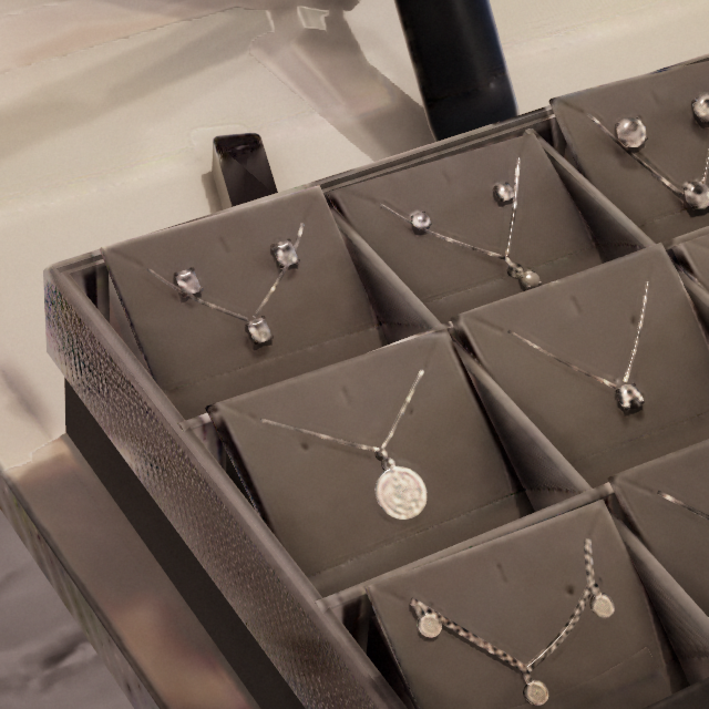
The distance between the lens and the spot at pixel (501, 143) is 64.0 cm.
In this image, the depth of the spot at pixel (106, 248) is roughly 58.8 cm.
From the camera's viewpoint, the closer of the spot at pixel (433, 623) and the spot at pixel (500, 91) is the spot at pixel (433, 623).
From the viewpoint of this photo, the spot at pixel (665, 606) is 53.0 cm away.
